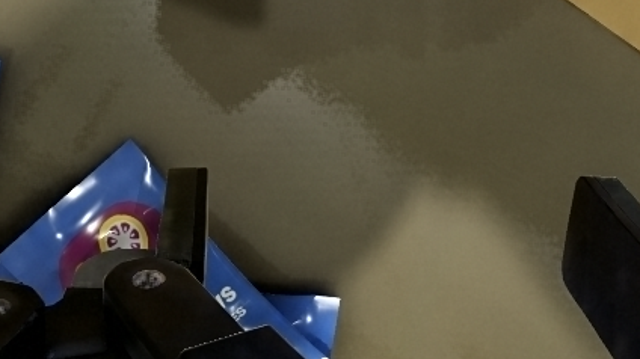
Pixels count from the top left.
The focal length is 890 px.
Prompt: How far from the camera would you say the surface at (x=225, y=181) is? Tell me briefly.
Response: Close to 252 mm.

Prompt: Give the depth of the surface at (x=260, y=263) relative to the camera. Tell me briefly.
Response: I'd say 262 mm.

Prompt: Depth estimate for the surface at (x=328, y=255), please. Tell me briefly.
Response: Looks like 263 mm.

